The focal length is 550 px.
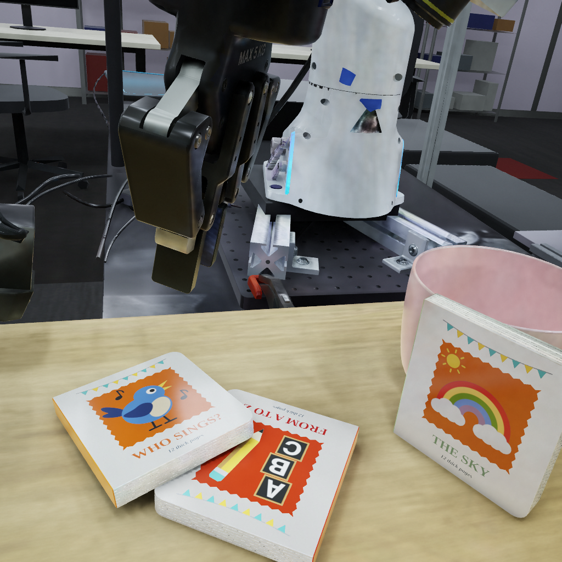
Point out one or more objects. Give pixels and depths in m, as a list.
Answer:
- white board book (463,357): 0.303 m

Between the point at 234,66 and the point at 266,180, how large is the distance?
500mm

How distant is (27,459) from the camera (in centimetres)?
31.1

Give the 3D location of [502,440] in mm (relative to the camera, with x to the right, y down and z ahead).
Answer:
(120, 87, 298)

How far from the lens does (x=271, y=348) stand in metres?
0.432

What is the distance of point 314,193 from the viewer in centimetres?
64.5

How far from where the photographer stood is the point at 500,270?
16.83 inches

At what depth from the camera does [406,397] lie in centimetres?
34.1

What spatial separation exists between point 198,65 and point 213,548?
0.223 meters

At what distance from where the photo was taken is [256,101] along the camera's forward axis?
24.9 cm

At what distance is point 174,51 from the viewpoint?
202 millimetres

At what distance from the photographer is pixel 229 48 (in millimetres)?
203

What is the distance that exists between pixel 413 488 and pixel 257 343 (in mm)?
168

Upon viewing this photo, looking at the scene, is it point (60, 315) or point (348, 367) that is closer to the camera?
point (348, 367)

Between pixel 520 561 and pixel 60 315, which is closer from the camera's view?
pixel 520 561

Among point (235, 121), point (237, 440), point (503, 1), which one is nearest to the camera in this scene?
point (503, 1)

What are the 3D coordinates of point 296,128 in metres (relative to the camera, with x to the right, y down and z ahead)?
(0.018, -0.180, 0.645)

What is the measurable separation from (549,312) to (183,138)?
0.332 m
